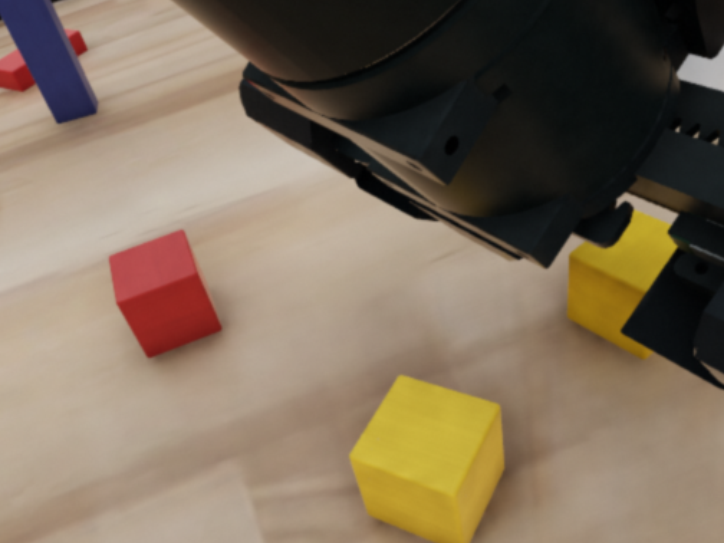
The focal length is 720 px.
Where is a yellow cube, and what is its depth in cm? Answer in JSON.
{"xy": [444, 437], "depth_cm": 18.3}
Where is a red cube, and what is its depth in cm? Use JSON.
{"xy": [145, 296], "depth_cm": 25.2}
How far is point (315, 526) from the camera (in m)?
0.207
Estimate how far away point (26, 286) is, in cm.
32.1
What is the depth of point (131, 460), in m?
0.238
